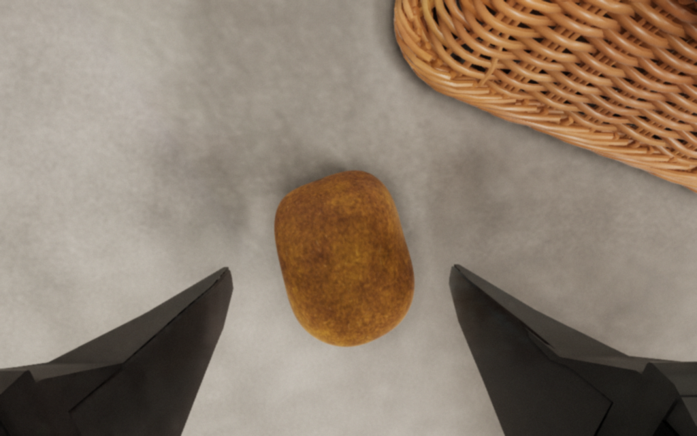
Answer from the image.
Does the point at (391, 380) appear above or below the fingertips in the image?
below
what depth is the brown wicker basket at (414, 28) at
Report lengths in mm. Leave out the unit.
145
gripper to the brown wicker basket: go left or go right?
right
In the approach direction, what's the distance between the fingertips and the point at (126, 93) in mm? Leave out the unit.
59
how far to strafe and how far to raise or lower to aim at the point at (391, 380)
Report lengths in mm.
26 to the right, 74 down
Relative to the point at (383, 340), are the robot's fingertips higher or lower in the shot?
higher
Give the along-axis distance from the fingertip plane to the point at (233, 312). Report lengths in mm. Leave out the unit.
26
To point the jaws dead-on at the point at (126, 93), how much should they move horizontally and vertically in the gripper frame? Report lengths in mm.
99 to the left, 66 up
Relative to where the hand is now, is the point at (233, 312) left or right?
left
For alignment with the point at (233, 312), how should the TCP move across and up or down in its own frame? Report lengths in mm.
55 to the left, 36 down
